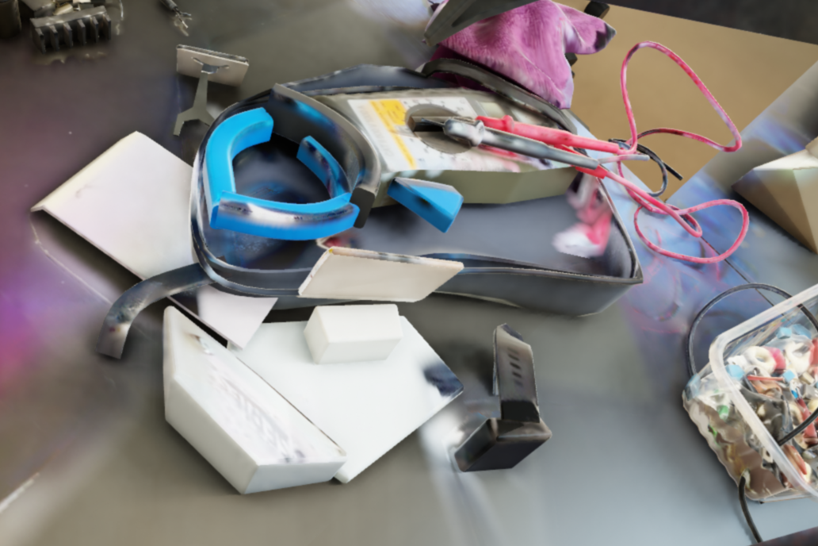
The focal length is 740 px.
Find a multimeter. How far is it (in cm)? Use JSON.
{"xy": [488, 154], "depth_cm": 43.1}
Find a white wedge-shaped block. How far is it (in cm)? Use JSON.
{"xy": [225, 399], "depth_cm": 33.0}
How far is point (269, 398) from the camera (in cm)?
34.9
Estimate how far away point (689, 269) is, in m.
0.533
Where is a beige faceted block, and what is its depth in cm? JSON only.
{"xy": [812, 198], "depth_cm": 55.4}
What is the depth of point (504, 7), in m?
0.419
